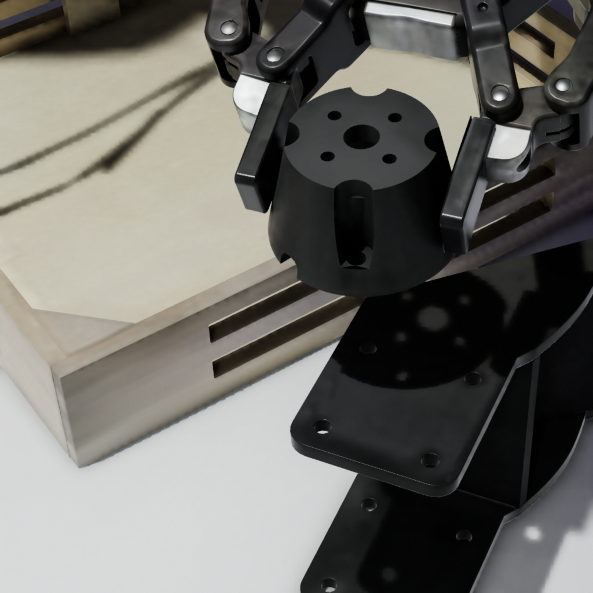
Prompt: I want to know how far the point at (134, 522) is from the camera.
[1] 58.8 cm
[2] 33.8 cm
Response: 1

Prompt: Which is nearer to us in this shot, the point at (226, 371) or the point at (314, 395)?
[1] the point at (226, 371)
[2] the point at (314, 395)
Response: 2

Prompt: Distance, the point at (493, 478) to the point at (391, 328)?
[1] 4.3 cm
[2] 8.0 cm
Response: 2

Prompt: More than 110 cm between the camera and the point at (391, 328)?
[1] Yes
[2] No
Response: 2

